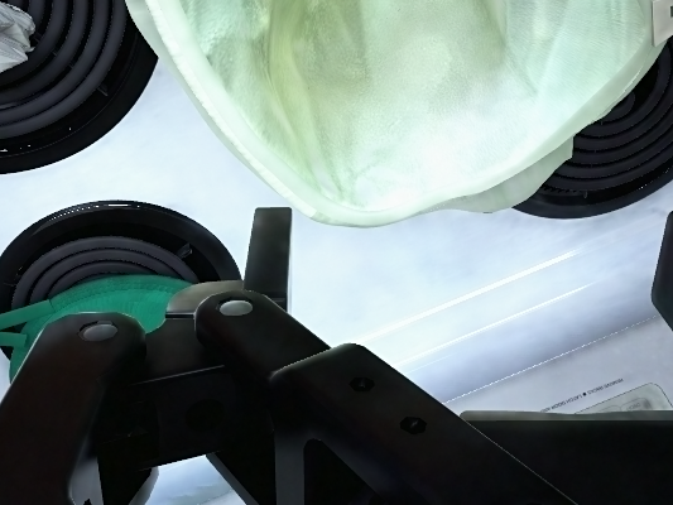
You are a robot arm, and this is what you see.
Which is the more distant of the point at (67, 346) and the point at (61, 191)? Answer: the point at (61, 191)
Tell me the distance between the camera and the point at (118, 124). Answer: about 55.4 cm
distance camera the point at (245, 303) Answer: about 11.6 cm
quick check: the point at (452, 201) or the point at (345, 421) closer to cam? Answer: the point at (345, 421)
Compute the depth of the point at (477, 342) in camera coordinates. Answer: about 70.4 cm
